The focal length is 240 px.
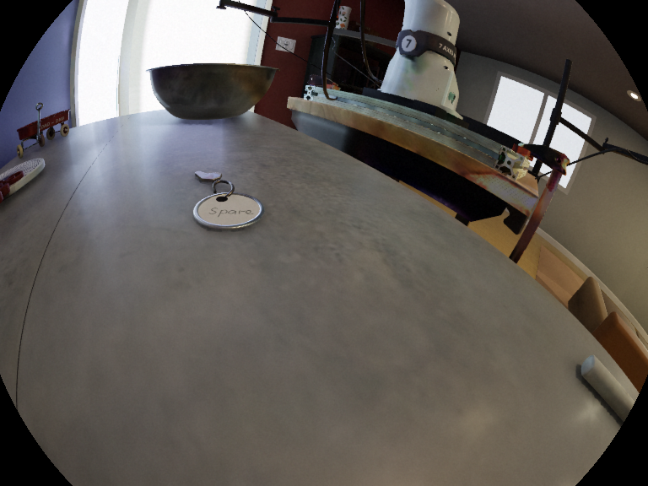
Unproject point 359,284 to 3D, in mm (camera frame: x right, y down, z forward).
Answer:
(12, 14, 79)

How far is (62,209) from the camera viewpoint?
0.074m

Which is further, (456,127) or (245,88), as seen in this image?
(456,127)

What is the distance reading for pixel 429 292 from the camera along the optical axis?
82 millimetres

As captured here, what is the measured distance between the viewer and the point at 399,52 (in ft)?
1.099

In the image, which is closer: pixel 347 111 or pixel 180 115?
pixel 180 115

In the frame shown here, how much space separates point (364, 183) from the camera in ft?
0.516

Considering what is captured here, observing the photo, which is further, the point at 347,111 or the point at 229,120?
the point at 347,111

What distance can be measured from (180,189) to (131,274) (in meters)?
0.063

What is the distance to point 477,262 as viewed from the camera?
105 mm

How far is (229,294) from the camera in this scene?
0.065m

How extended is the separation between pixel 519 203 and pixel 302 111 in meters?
0.504

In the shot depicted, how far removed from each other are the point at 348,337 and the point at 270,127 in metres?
0.269

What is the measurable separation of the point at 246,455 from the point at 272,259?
2.37 inches

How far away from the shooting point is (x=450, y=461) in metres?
0.034

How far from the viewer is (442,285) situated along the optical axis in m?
0.086

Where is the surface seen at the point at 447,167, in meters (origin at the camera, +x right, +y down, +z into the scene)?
(0.187, -0.114, 0.320)
